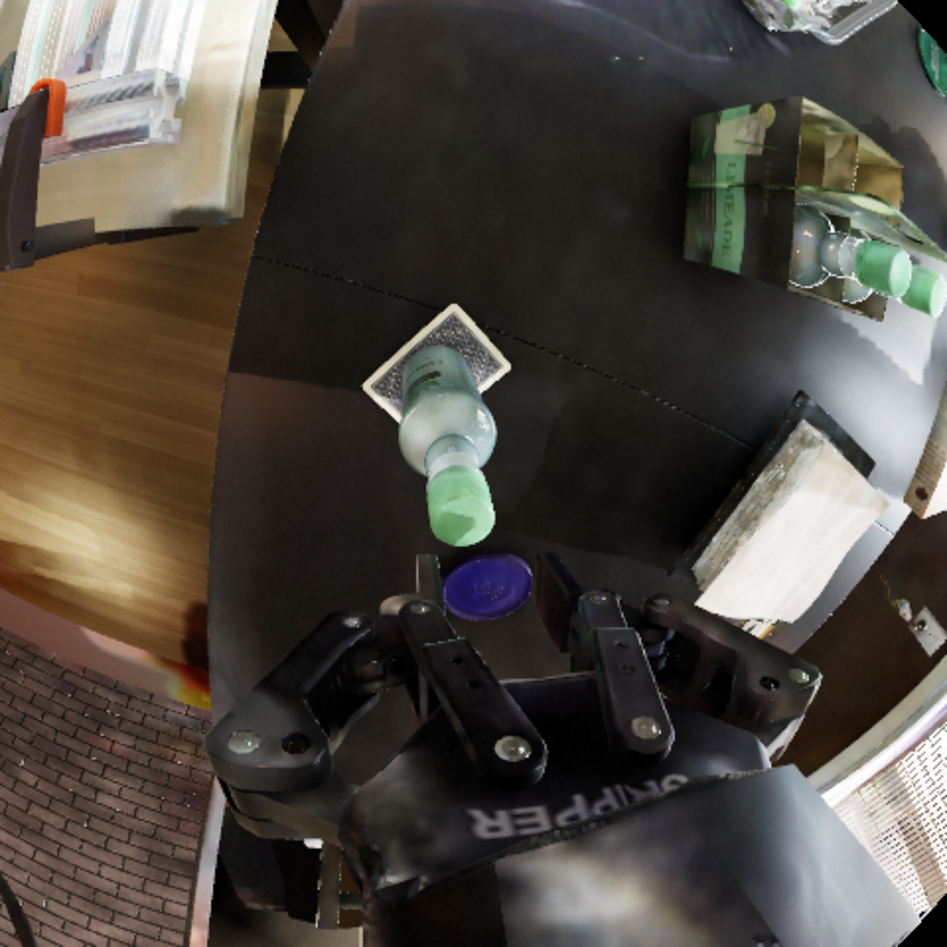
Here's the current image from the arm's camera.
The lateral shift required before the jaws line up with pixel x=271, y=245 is 11.7 centimeters to the left.
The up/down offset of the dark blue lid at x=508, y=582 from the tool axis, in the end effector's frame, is 12.3 centimeters down.
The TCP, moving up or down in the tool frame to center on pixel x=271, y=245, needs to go 16.1 centimeters up.
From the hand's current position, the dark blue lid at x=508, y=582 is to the right.
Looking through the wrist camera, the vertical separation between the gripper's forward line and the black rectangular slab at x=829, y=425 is 4.8 centimeters up.
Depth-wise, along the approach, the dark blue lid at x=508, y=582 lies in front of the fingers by 22.6 centimeters.
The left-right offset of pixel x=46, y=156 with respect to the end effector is 22.6 centimeters to the left.
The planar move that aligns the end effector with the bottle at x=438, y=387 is 1.2 centimeters to the left and 6.6 centimeters up.
